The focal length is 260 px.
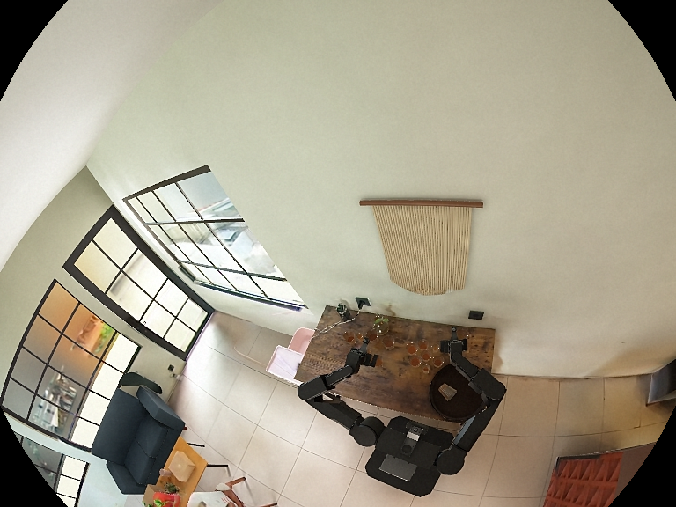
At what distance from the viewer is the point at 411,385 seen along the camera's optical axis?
4.263 feet

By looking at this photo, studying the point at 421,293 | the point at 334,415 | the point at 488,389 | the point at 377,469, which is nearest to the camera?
the point at 488,389

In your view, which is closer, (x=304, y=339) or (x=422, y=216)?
(x=422, y=216)

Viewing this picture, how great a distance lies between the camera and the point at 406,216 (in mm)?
947

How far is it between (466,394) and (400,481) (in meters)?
1.091

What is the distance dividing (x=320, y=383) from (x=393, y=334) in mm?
647

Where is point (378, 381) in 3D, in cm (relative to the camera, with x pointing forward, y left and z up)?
(137.9, -23.9, -76.3)

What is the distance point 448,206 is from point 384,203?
0.237m

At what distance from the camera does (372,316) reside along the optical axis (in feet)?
5.576

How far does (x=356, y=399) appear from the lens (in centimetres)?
134.2

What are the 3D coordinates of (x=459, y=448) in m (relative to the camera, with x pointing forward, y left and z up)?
(0.749, -0.497, -0.800)

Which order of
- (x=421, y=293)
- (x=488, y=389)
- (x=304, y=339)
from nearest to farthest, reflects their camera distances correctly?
(x=488, y=389) < (x=421, y=293) < (x=304, y=339)

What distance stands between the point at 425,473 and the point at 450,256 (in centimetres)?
177.9

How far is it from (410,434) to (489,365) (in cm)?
68.8

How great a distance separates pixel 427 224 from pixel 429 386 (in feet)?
3.046

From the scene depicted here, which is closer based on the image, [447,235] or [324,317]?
[447,235]

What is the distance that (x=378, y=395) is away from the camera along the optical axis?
1.318 m

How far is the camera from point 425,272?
1.146 metres

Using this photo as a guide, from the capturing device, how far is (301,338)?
229.3cm

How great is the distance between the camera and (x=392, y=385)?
1333 millimetres

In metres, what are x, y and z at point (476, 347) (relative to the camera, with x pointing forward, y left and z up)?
(1.307, -0.832, -0.563)

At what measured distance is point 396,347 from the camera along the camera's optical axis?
149.3 centimetres

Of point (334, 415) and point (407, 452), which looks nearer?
point (407, 452)
